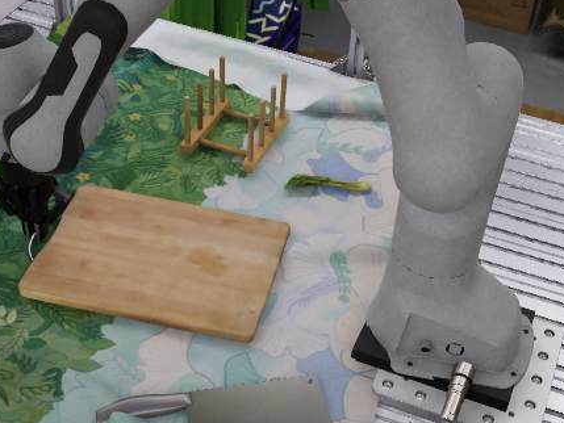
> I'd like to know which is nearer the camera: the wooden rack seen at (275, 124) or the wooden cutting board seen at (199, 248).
The wooden cutting board.
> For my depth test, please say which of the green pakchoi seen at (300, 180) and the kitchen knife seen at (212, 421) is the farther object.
The green pakchoi.
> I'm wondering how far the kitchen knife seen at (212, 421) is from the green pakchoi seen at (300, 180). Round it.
48 cm.
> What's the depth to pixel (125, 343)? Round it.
131 cm.
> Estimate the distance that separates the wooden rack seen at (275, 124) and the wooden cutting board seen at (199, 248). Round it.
34 cm.
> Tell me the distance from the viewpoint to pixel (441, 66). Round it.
99 cm.
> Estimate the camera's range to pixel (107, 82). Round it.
124 cm.
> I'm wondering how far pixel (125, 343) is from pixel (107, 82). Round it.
35 cm.
